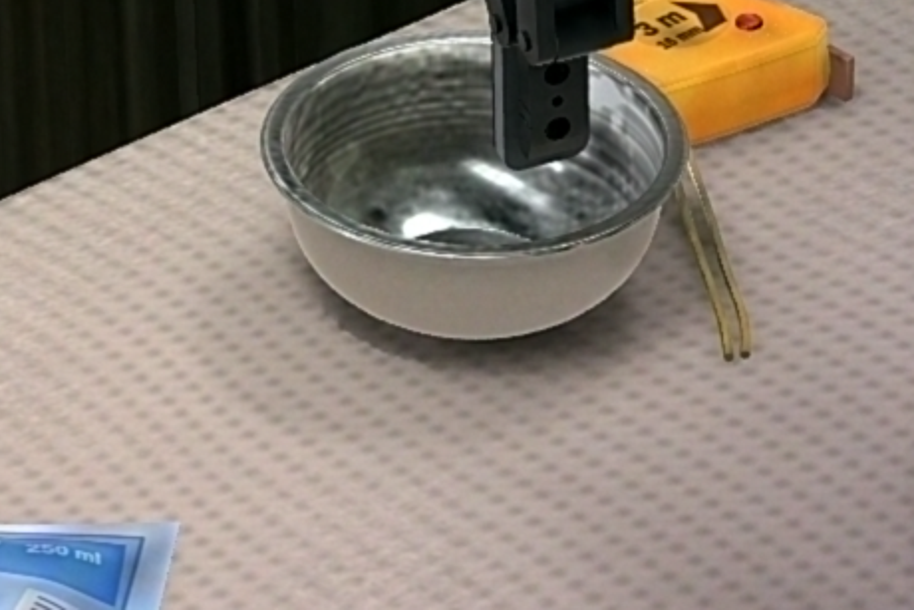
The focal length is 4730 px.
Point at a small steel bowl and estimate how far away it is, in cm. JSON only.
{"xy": [549, 245], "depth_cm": 145.1}
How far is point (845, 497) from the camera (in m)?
1.425
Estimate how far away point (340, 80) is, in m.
1.545
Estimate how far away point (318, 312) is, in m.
1.524
